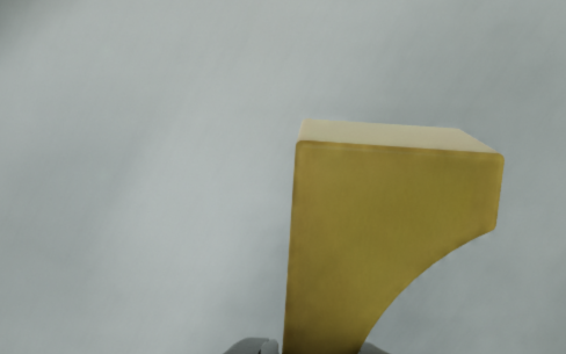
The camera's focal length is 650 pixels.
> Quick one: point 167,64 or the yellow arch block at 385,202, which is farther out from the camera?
Point 167,64
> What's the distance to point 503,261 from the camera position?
Approximately 8.4 inches
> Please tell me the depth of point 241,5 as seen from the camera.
Approximately 7.1 inches
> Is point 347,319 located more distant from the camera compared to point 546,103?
No
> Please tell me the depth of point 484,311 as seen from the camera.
Approximately 8.6 inches
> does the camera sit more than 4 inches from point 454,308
Yes
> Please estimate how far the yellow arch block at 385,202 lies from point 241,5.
Approximately 4.6 inches
